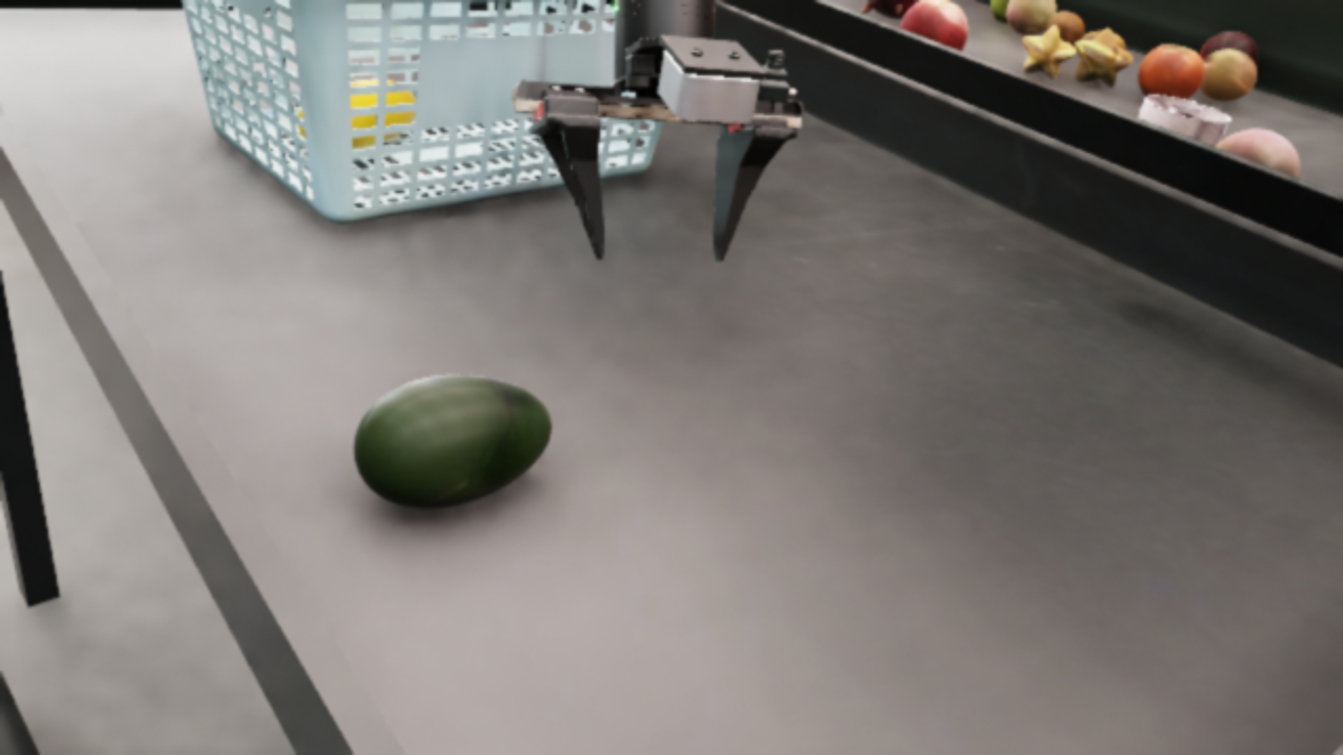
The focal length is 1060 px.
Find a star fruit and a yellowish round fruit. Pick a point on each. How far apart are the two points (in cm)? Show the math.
Star fruit: pixel (1050, 55), depth: about 131.2 cm
Yellowish round fruit: pixel (1226, 76), depth: about 136.2 cm
Gap in the image plane: about 24.4 cm
Depth gap = 136.2 - 131.2 = 5.0 cm
Straight-line distance = sqrt(gap in the image plane^2 + depth gap^2) = sqrt(24.4^2 + 5.0^2) = 24.9 cm
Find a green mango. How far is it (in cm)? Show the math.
Pixel: (475, 454)
Edges: (355, 442), (549, 442)
Size in pixels = 549 - 355 = 194 px
Actual size: about 9.5 cm
Depth = focal length * actual size / size in pixels = 1060 * 9.5 / 194 = 51.9 cm
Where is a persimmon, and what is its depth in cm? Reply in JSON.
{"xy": [1159, 76], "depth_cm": 130.7}
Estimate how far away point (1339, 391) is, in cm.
81.8
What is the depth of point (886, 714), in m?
0.461
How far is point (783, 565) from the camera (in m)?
0.536
